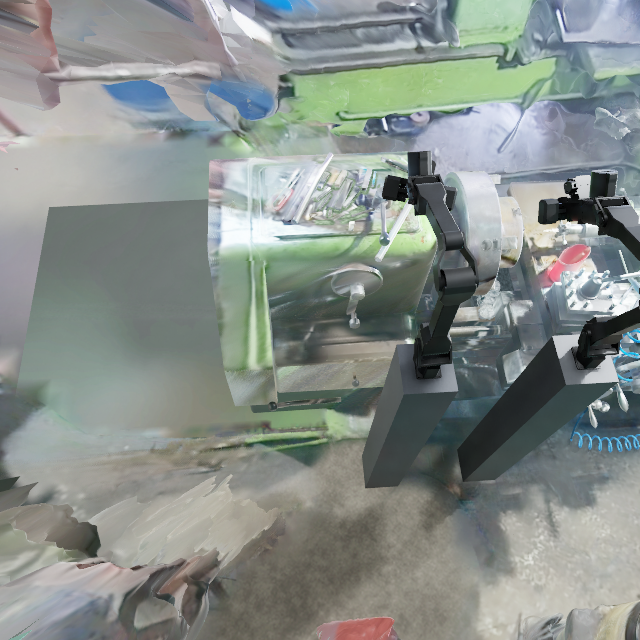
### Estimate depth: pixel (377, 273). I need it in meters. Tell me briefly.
1.76 metres from the camera.

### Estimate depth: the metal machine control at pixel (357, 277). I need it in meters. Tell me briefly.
1.76 metres from the camera.

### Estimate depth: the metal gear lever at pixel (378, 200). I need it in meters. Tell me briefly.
1.70 metres from the camera.

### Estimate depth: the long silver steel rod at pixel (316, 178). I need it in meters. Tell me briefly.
1.76 metres from the camera.

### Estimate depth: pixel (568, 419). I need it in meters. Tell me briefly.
1.78 metres from the camera.

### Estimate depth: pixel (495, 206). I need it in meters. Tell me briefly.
1.71 metres from the camera.

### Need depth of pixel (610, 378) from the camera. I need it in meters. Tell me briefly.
Maybe 1.51 metres.

